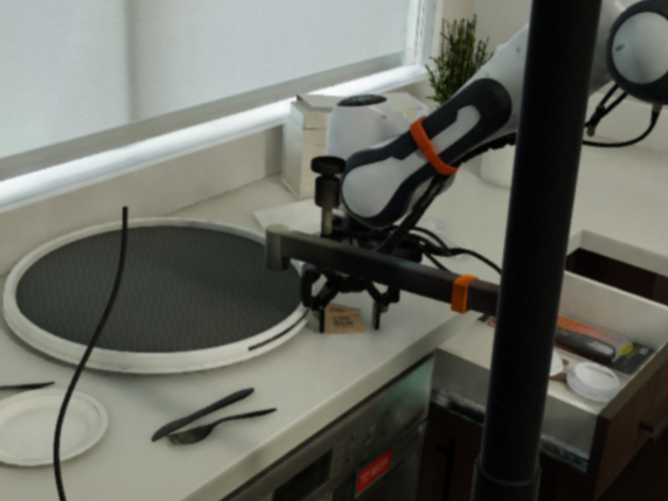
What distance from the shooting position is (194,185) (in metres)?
1.814

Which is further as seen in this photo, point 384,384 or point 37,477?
point 384,384

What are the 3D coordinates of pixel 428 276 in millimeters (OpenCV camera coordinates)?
(85, 23, 881)

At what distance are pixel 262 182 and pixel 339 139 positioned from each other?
2.239 ft

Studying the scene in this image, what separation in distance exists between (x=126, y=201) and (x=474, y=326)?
660mm

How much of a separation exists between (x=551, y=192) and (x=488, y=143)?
59.6 cm

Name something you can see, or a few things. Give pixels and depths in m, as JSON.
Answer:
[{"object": "black plastic knife", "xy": [164, 431], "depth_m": 1.186}, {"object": "brown sugar packet", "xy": [332, 324], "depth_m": 1.437}, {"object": "open drawer", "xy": [573, 439], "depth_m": 1.424}, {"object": "green plant", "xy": [460, 64], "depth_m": 2.050}]

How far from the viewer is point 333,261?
0.939 metres

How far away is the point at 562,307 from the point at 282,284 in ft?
1.990

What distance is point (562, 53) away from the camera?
0.521 meters

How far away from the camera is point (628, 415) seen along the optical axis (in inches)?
55.61

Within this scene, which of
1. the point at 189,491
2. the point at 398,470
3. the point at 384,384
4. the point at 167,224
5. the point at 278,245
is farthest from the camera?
the point at 167,224

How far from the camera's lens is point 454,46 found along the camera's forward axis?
2041mm

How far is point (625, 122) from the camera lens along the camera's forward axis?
2.303 metres

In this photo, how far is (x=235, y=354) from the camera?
4.317 feet

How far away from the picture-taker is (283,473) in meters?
1.238

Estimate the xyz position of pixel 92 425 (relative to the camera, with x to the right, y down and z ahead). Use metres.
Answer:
(-0.289, 0.210, 1.182)

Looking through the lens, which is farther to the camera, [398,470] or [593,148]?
[593,148]
